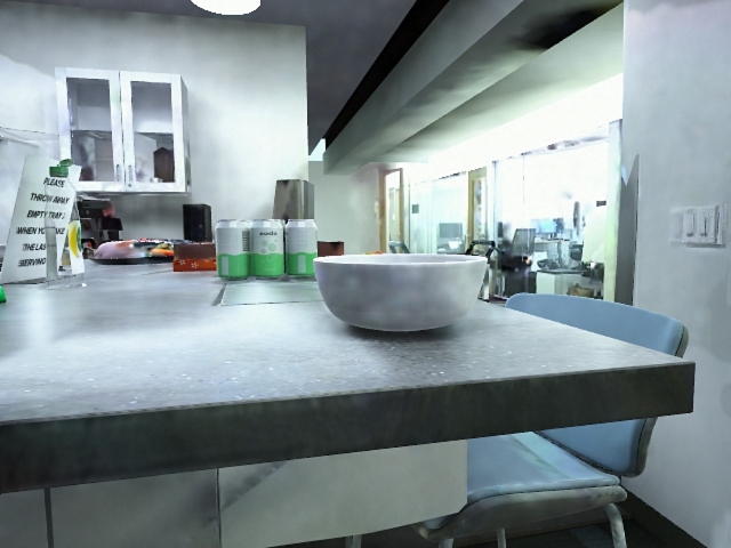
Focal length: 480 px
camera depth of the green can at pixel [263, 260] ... 94.3 centimeters
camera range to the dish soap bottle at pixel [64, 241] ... 84.1 centimeters
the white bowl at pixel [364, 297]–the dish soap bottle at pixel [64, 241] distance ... 69.1 centimeters
